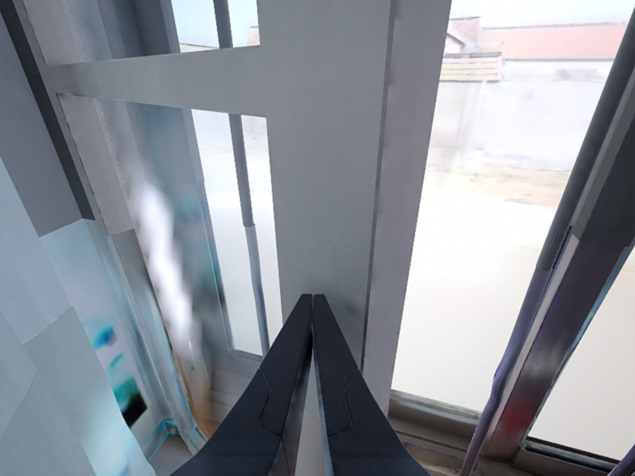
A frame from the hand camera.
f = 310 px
how much left or right till im lined up with the surface at [283, 59]
Answer in cm.

0.8cm to the left

Does aligning the hand with the surface at [125, 78] involve moving right?
A. No B. Yes

A

For this image, determine the depth of the surface at [125, 78].
A. 17.2cm B. 9.7cm

A

What's the approach distance from the fingertips to the surface at [283, 59] (cm)?

2.9cm

